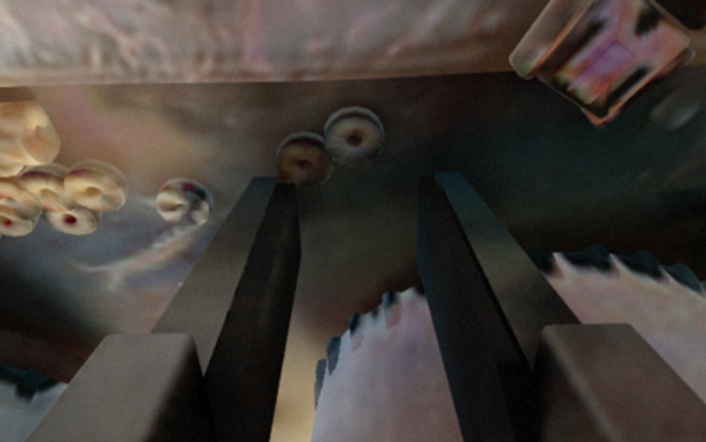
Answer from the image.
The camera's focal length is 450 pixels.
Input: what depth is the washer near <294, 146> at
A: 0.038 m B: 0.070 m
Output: B
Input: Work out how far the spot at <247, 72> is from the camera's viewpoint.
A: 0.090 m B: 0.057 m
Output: B
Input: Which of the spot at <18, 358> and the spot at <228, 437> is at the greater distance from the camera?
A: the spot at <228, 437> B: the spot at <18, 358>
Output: B
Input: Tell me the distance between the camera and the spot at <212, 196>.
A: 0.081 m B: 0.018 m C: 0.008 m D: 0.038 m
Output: A
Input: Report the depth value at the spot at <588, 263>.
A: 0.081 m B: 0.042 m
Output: A
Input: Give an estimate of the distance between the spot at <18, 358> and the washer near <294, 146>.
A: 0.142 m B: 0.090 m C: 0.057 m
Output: B
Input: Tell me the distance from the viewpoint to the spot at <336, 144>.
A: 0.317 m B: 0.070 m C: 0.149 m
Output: B
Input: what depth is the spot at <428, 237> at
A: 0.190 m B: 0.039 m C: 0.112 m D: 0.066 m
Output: D
